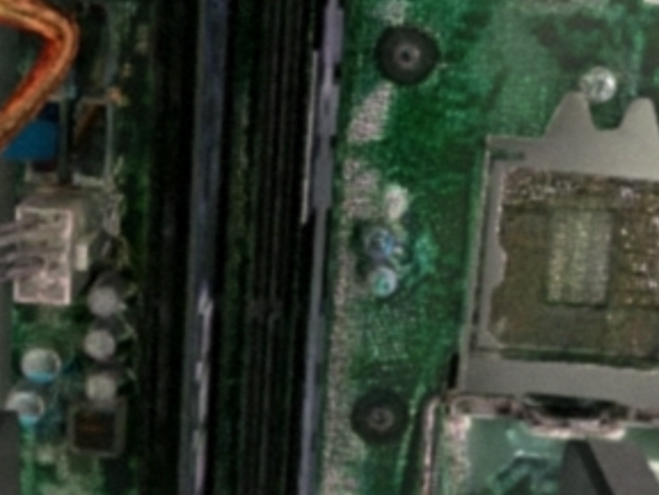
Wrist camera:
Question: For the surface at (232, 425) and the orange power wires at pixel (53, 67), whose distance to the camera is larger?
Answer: surface at (232, 425)

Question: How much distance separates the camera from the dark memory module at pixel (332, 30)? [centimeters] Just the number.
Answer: 26.0

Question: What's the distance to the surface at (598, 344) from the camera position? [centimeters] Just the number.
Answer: 30.1

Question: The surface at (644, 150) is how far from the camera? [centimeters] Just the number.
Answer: 28.9

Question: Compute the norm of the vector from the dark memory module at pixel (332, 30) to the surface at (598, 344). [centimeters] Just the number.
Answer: 9.0

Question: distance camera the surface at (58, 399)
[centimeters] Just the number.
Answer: 30.7

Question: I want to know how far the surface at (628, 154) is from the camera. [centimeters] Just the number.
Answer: 28.9

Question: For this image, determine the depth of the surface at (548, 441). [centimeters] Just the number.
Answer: 30.9

